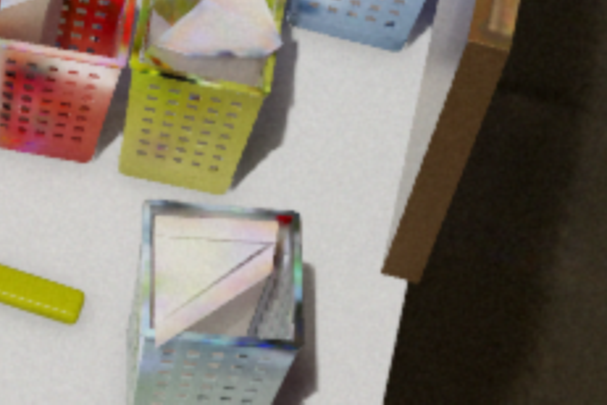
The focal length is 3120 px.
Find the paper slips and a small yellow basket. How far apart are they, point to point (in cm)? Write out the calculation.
Paper slips: at (195, 3), depth: about 158.3 cm
Small yellow basket: at (203, 88), depth: about 157.2 cm
Difference across the image: about 4.3 cm
Depth difference = 158.3 - 157.2 = 1.1 cm
Straight-line distance = sqrt(difference across the image^2 + depth difference^2) = sqrt(4.3^2 + 1.1^2) = 4.4 cm
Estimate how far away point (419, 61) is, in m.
1.721
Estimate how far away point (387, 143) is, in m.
1.686
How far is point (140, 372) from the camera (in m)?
1.503
